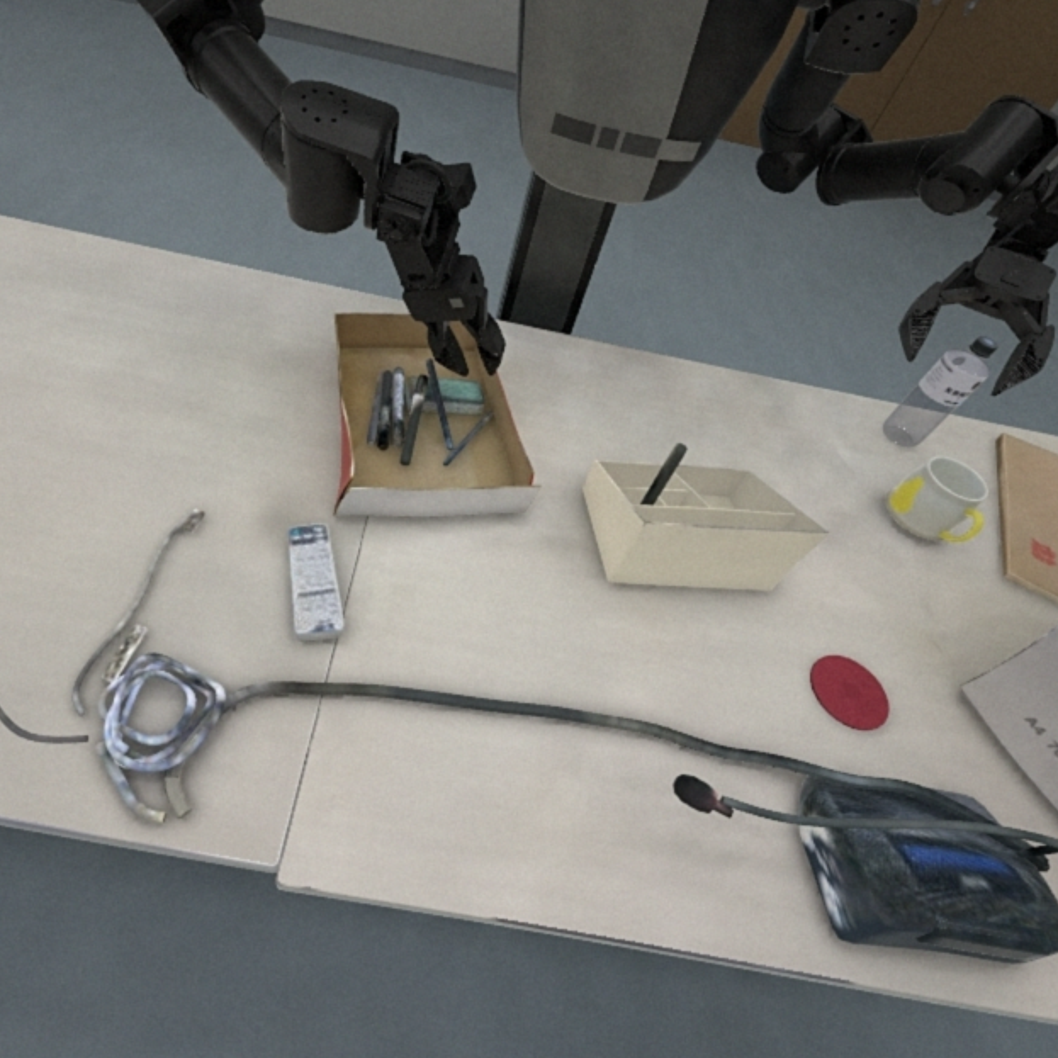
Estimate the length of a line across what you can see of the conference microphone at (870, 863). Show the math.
Actual size ≈ 14.7 cm
Opposite edges: (860, 944), (880, 791)
Apparent size = √((880 − 860)² + (944 − 791)²) = 154 px
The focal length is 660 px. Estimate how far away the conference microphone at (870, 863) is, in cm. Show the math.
Distance = focal length × actual size ÷ apparent size = 660 × 14.7 ÷ 154 = 63.0 cm
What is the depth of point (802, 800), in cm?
67.1
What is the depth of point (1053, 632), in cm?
69.1
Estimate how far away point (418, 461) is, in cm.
88.9
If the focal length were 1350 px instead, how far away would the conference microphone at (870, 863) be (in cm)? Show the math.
Distance = focal length × actual size ÷ apparent size = 1350 × 14.7 ÷ 154 = 128.9 cm
